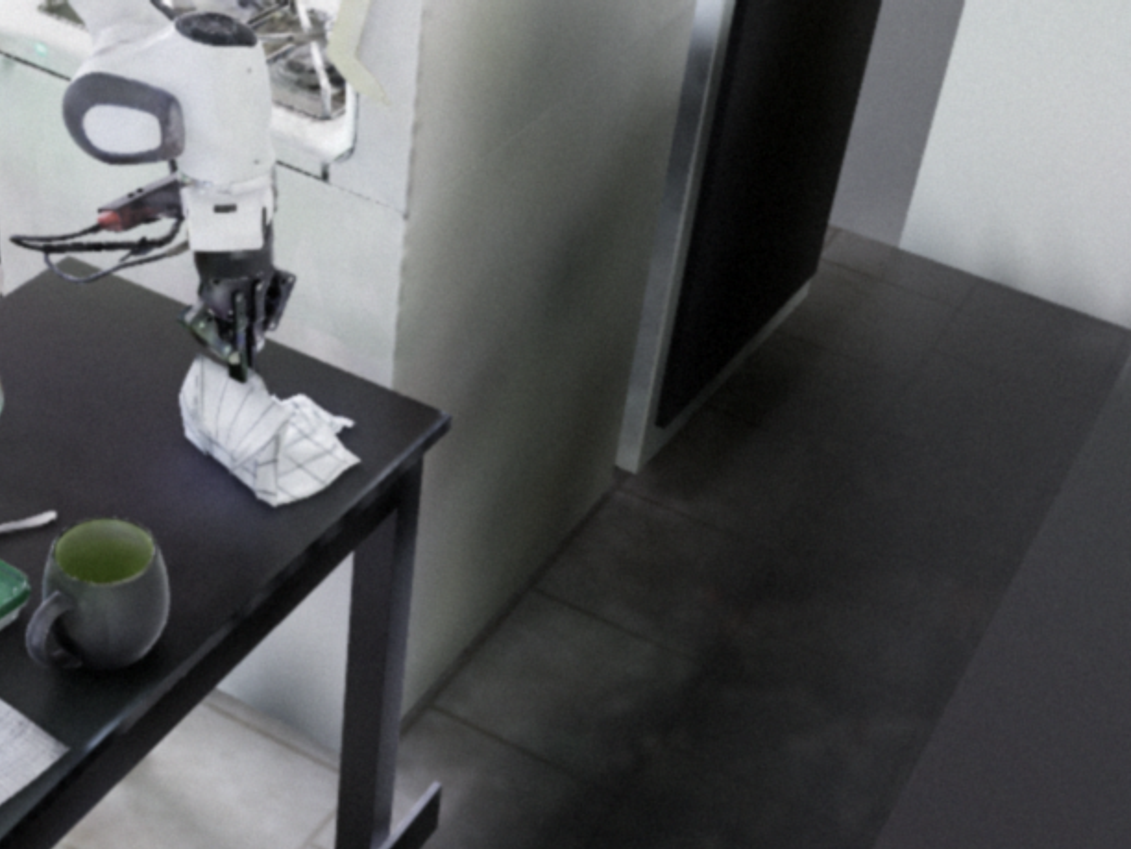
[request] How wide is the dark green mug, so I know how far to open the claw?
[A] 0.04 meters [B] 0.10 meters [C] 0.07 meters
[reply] [B] 0.10 meters
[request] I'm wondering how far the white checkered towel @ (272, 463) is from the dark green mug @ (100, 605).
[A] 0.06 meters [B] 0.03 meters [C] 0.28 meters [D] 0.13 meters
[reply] [C] 0.28 meters
